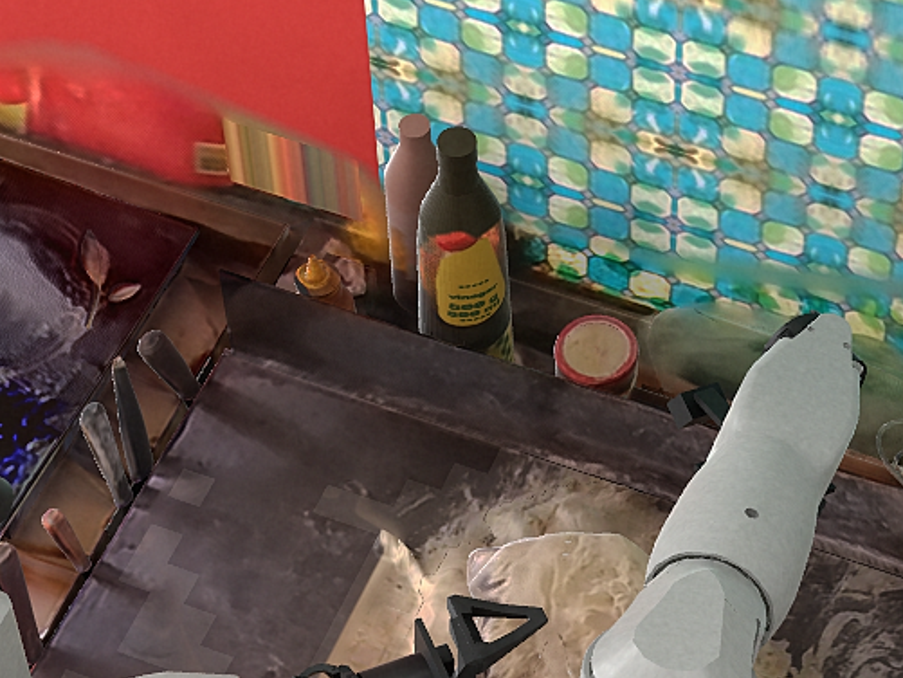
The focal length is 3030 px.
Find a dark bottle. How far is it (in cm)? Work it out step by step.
Pixel: (446, 242)
Edge pixels: (418, 268), (508, 262)
Apparent span = √((508 - 418)² + (268 - 262)²) = 90 px
Physical span ≈ 7.8 cm
Distance = focal length × physical span / apparent span = 3030 × 7.8 / 90 = 262.6 cm
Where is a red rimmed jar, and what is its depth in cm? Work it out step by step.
Pixel: (604, 343)
Edge pixels: (557, 338), (637, 363)
Apparent span = √((637 - 557)² + (363 - 338)²) = 84 px
Physical span ≈ 7.4 cm
Distance = focal length × physical span / apparent span = 3030 × 7.4 / 84 = 266.9 cm
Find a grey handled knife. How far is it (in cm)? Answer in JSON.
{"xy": [123, 494], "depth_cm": 270.3}
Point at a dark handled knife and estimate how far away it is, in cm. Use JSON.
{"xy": [127, 393], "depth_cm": 269.2}
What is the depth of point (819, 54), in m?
2.442
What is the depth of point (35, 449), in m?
2.693
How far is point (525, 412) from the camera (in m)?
2.684
